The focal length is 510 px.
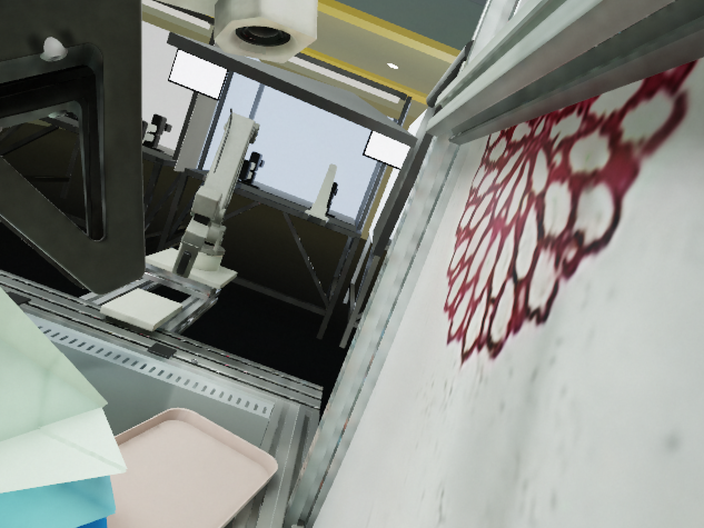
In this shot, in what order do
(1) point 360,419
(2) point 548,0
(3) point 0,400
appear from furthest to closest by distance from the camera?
(1) point 360,419 → (3) point 0,400 → (2) point 548,0

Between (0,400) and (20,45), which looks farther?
(0,400)

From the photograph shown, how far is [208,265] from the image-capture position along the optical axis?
36.54 inches

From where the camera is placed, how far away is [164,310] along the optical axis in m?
0.748

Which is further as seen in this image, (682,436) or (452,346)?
(452,346)

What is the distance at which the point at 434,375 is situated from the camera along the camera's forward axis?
25.2 cm

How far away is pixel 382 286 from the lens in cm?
41.0

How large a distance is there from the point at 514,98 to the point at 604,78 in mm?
88

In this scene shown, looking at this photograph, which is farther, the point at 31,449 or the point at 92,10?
the point at 31,449

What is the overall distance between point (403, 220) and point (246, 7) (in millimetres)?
255

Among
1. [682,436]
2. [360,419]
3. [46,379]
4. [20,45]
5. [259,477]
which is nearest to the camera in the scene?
[682,436]

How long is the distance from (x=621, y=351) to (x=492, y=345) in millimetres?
78

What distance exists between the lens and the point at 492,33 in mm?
380

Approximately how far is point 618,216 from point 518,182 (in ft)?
0.318

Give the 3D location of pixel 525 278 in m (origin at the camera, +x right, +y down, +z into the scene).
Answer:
(0.062, 0.005, 0.181)

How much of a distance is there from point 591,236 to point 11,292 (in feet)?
2.380

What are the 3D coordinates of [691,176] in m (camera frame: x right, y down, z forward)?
(0.073, -0.019, 0.111)

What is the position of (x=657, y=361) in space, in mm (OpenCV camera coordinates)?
(60, 19, 101)

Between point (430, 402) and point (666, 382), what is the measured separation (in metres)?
0.151

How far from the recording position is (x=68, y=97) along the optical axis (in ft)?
0.551

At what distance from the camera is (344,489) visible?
37.1 cm

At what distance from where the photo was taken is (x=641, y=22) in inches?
5.10

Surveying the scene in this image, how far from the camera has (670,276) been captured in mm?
106
